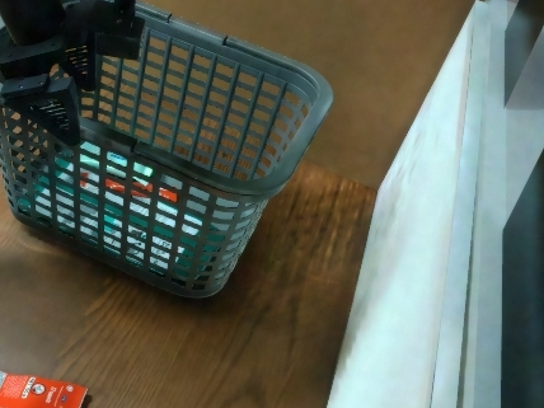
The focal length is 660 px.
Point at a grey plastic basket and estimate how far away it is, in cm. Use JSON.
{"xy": [248, 200], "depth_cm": 74.0}
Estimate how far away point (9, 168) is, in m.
0.890
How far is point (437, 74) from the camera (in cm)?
104.0
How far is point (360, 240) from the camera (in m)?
1.120
